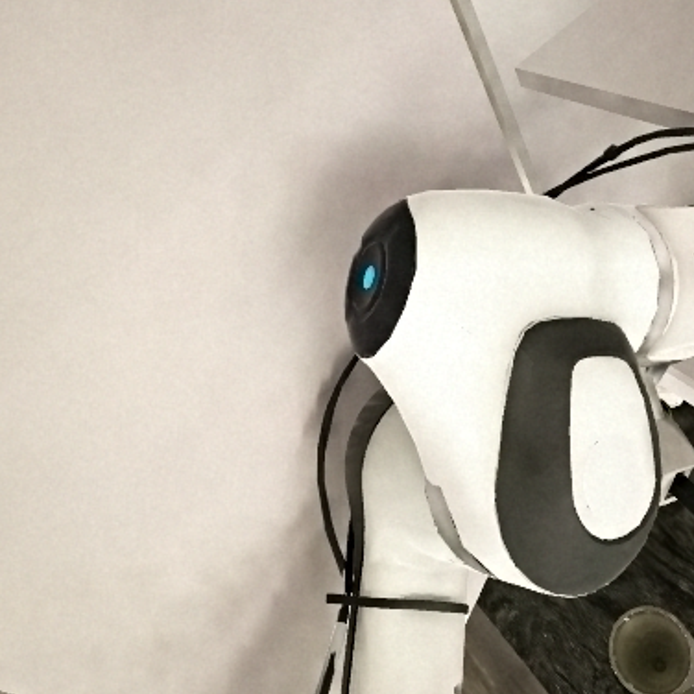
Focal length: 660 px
the round tapered container at [661, 656] distance from lens	91 centimeters
estimated width of the round tapered container at [661, 656]	11 centimeters
